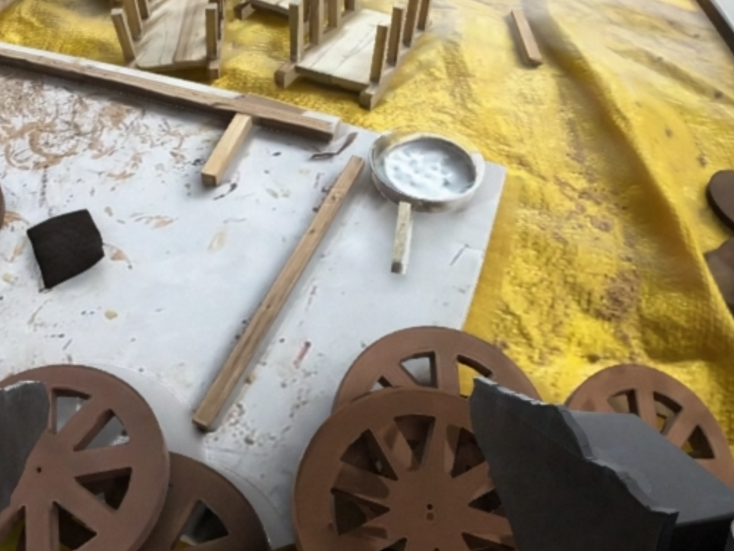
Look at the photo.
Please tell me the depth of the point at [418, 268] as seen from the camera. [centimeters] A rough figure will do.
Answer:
44
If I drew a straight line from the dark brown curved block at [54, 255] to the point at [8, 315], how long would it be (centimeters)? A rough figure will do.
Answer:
5
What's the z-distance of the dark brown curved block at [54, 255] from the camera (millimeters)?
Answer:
404
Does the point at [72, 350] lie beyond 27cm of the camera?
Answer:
yes
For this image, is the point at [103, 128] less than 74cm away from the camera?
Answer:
yes
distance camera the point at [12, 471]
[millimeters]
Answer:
86
